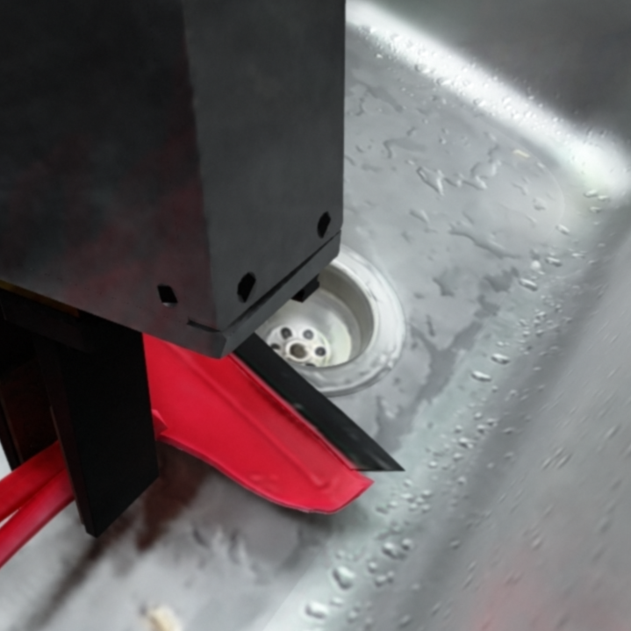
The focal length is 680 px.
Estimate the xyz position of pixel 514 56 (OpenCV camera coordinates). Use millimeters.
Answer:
(144, -187, 469)

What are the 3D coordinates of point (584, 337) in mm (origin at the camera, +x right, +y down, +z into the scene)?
(122, 10, 301)

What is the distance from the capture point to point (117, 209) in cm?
10.9

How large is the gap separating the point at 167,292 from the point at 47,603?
0.485 feet

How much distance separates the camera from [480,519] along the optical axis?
235mm

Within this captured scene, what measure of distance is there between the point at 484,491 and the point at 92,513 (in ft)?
0.449

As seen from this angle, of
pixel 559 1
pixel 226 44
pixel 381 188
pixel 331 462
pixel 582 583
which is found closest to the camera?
pixel 226 44

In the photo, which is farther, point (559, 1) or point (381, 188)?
point (559, 1)

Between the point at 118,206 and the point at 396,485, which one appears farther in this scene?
the point at 396,485

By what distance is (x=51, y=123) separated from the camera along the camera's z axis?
107mm

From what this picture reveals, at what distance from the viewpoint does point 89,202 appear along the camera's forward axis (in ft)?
0.366

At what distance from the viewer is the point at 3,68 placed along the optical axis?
0.106 metres

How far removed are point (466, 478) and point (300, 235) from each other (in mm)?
171

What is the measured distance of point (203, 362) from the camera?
240 millimetres

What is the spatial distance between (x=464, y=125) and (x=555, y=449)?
0.314 meters

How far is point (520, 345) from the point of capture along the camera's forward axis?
13.05 inches

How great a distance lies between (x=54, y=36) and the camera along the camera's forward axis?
9.7 centimetres

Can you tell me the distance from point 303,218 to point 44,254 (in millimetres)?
48

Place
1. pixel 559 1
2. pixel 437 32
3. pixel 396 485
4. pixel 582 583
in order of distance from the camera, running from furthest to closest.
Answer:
pixel 437 32
pixel 559 1
pixel 396 485
pixel 582 583

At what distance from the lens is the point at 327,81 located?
0.119 metres

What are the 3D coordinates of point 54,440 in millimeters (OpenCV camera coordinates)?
(-76, 36, 206)

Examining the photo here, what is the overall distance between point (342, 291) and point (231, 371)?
0.118m

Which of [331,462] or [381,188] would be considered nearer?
[331,462]
